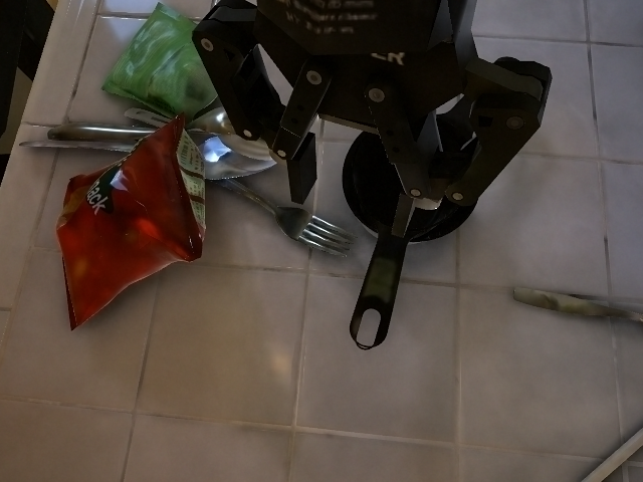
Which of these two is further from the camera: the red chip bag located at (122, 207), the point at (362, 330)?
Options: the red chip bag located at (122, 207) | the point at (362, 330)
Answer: the point at (362, 330)
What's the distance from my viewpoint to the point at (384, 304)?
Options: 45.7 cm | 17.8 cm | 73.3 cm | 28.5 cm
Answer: 28.5 cm
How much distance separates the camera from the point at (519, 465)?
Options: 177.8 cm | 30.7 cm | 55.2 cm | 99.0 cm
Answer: 30.7 cm
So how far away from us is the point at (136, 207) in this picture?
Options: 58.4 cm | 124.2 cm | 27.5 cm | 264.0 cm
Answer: 27.5 cm
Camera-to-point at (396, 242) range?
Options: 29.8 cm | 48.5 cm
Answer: 29.8 cm
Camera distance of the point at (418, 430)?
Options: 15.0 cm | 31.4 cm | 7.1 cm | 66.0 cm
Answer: 31.4 cm
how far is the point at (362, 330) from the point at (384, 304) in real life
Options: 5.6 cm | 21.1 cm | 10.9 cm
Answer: 5.6 cm
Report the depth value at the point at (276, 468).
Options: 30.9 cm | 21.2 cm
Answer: 30.9 cm
